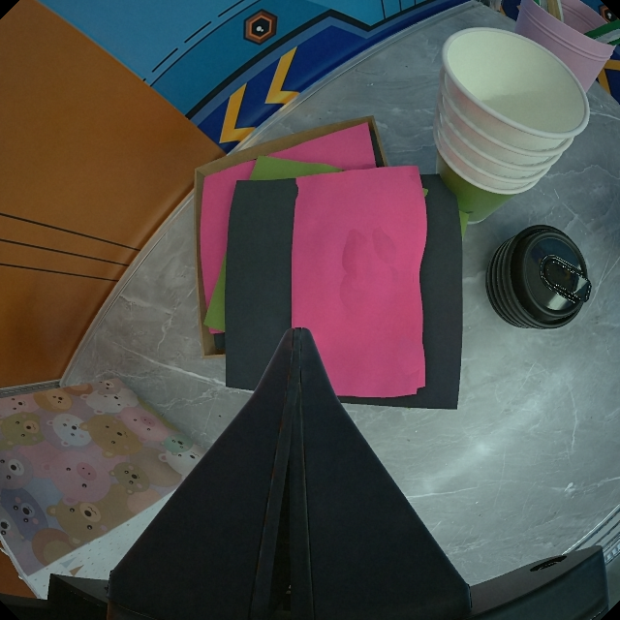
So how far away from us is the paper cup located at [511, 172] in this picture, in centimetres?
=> It's roughly 13.4 centimetres from the lens.
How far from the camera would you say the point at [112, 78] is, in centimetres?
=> The point at [112, 78] sits about 17.2 centimetres away.
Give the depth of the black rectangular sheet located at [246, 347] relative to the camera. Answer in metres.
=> Close to 0.248 metres.
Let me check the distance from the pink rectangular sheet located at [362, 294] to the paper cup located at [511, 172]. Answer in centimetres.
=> About 13.5 centimetres, straight-line.
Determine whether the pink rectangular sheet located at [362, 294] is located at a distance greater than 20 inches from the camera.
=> No.
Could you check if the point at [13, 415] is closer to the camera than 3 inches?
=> No.
